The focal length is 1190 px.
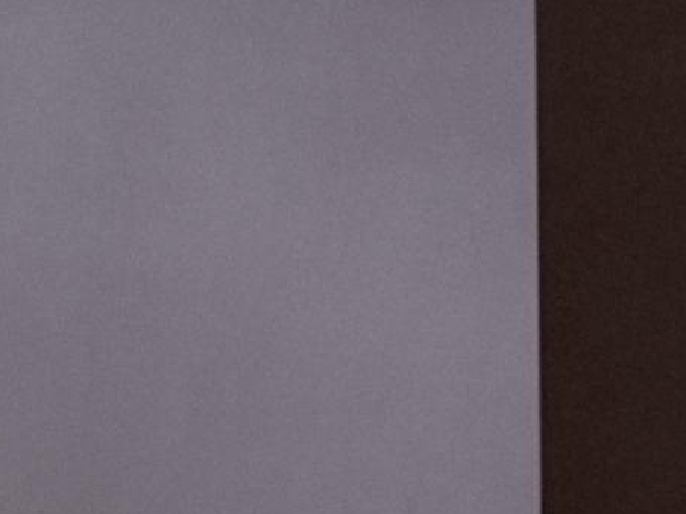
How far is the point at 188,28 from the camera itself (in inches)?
15.78

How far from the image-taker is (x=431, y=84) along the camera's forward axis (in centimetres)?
39.4

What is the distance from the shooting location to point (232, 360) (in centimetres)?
39.8

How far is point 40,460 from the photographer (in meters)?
0.403

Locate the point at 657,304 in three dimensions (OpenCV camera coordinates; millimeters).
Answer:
(253, 38, 949)

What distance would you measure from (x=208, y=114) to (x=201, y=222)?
0.036 metres

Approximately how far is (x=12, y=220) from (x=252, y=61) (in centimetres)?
9.6

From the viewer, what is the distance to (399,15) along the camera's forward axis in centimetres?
39.5

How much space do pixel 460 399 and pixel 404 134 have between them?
3.50 inches

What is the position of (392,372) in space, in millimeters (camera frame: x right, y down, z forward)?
(16, 37, 394)

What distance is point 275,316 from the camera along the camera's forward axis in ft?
1.303

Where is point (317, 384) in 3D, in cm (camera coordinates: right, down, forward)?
(-0.8, 4.1, 39.6)

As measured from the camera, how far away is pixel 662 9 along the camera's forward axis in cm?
95.1

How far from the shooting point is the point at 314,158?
1.302 ft

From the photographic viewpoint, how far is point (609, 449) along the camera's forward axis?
0.950m
